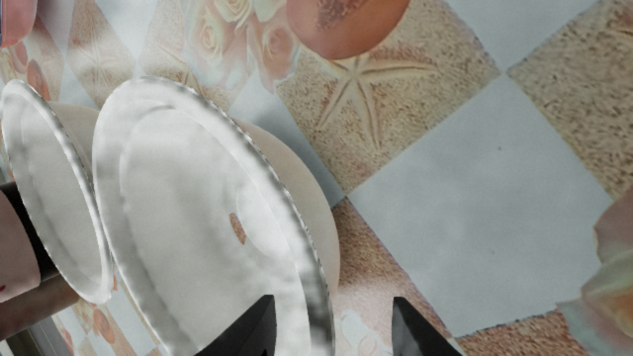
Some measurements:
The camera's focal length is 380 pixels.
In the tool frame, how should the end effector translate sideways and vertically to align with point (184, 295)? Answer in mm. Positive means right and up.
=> [-75, -49]
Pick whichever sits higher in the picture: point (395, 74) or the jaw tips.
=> Point (395, 74)
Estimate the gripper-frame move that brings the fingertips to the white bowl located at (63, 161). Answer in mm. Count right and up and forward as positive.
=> [-193, -15, 155]
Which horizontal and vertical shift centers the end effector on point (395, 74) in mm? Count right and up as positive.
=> [18, 63]
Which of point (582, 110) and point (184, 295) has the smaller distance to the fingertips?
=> point (582, 110)
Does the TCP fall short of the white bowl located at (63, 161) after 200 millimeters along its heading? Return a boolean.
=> False
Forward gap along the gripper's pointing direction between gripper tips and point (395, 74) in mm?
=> 37
